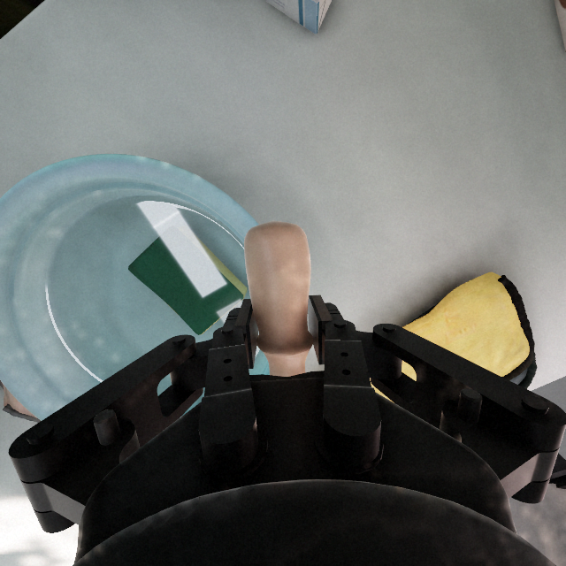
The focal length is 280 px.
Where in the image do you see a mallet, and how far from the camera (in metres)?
[280, 273], 0.122 metres

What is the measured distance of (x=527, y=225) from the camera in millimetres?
288

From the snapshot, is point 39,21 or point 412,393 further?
point 39,21

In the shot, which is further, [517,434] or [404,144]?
[404,144]

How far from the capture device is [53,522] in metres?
0.068

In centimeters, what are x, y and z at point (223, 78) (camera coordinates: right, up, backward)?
(-5.4, 18.4, -25.3)

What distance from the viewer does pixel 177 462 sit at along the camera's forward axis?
2.39 inches

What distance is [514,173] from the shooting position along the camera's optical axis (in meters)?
0.274

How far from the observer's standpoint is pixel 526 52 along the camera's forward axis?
24.5 centimetres

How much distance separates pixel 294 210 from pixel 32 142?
0.260m

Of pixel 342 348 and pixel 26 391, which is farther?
pixel 26 391

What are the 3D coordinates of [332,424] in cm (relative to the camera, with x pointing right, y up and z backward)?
(1.0, -2.9, -5.8)

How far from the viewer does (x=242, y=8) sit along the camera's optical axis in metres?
0.238

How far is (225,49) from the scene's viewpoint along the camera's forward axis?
9.70 inches

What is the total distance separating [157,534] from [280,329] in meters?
0.106

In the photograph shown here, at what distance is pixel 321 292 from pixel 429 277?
0.386 feet

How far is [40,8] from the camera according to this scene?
0.239 meters

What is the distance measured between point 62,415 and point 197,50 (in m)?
0.295
